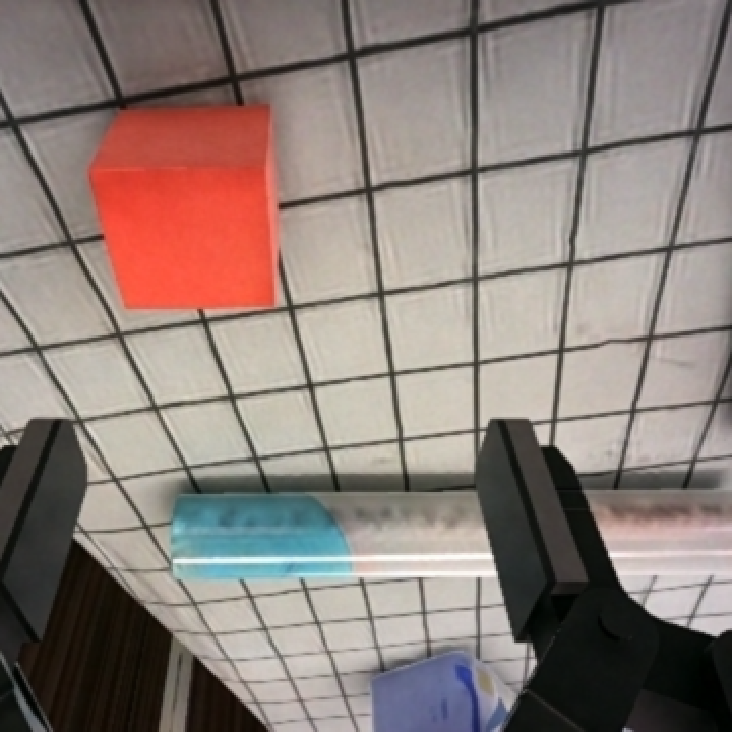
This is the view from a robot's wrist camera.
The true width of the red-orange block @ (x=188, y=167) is 5.8 centimetres.
